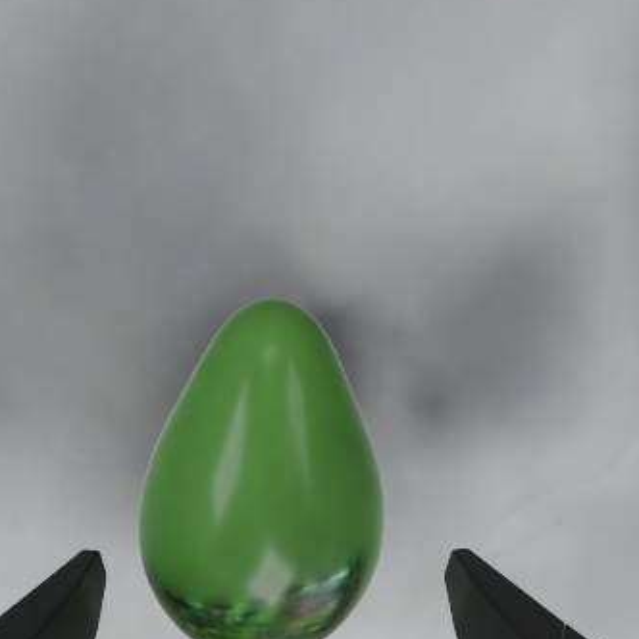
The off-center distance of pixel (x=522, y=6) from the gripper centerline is 0.054 metres right.
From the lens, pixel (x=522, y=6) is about 0.098 metres away.
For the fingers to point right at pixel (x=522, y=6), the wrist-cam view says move up.
